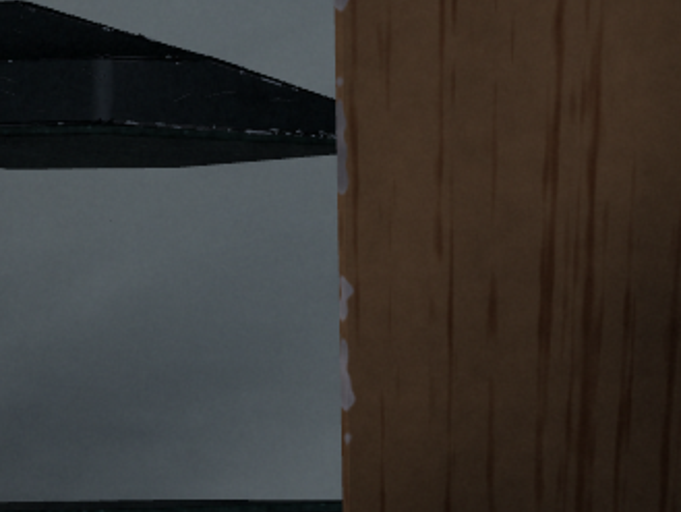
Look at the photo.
Which is closer to the camera if you compare the spot at (537, 355) and the spot at (203, 32)?
The spot at (537, 355)
Camera distance of the spot at (446, 276) in centimetres?
Around 9.2 centimeters
Quick one: depth of the spot at (677, 125) in centimetres?
Around 8.8 centimeters
Depth estimate for the spot at (127, 442), please. (in centimetres)
Around 42.0 centimeters
How far is the spot at (446, 276) from the spot at (609, 425) in centimetres?
Around 1.2 centimeters
